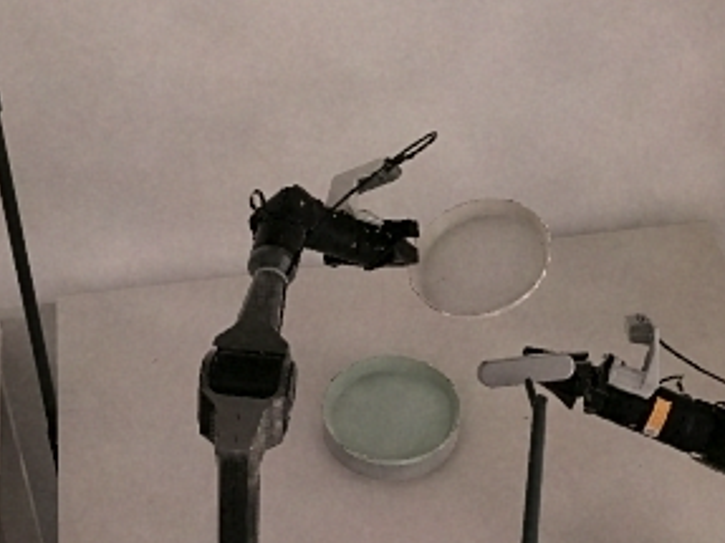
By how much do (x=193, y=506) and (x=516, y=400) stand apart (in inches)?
18.35

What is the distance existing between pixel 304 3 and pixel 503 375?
2.382ft

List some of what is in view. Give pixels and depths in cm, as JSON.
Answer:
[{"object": "white round dish", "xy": [491, 238], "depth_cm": 195.5}, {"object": "green round dish", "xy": [392, 405], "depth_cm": 206.7}]

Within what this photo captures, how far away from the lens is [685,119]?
2.218 metres

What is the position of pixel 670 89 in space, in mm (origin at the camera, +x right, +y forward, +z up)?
(440, 2173, 260)

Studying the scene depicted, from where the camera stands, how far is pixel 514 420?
208.3 cm

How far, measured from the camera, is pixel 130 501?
78.35 inches

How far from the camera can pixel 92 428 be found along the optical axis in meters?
2.079

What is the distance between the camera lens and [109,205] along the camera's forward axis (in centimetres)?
215.6

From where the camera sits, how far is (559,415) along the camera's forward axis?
82.22 inches

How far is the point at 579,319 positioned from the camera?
2217 millimetres

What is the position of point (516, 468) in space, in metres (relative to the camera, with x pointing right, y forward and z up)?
(0.202, 2.024, -0.257)

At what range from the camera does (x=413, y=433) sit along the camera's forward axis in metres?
2.033
